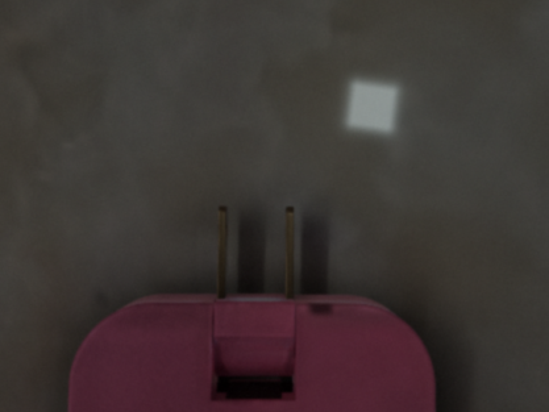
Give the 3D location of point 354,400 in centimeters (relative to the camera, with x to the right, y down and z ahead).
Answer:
(1.4, 3.4, 12.6)

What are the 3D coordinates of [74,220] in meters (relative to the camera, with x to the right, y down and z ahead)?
(-0.040, 0.003, 0.143)

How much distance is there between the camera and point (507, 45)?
0.144m

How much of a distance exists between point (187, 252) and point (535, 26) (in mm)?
86

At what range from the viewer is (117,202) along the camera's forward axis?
143 mm

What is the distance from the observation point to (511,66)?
144 mm

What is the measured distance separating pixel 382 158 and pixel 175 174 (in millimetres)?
42

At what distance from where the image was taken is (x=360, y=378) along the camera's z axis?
12.6 centimetres

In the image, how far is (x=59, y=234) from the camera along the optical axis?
0.143m

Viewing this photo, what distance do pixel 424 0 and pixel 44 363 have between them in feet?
0.351

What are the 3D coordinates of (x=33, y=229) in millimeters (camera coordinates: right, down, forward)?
(-48, 5, 143)

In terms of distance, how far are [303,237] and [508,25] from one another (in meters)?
0.062

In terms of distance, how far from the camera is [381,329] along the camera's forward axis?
126 mm

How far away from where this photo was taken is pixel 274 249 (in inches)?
5.63

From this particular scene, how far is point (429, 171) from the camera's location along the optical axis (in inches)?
5.65

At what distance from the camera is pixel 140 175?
143 millimetres

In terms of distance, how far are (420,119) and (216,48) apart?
0.045m

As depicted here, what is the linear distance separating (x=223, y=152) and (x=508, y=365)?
7.2 centimetres
